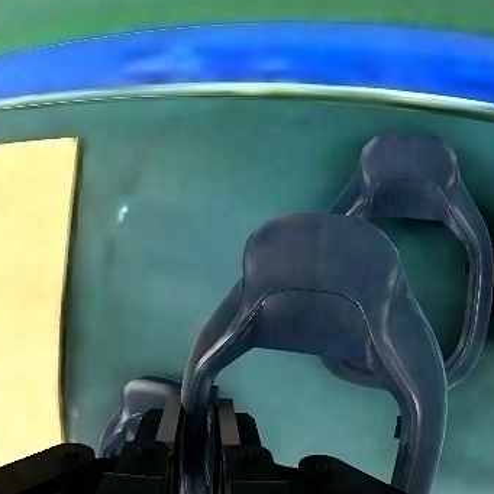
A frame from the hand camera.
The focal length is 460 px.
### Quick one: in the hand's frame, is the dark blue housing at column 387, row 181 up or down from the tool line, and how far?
88 mm up

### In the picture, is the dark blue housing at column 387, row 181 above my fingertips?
yes

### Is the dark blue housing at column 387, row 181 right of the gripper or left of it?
right

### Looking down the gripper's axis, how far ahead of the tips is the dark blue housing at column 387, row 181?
51 mm

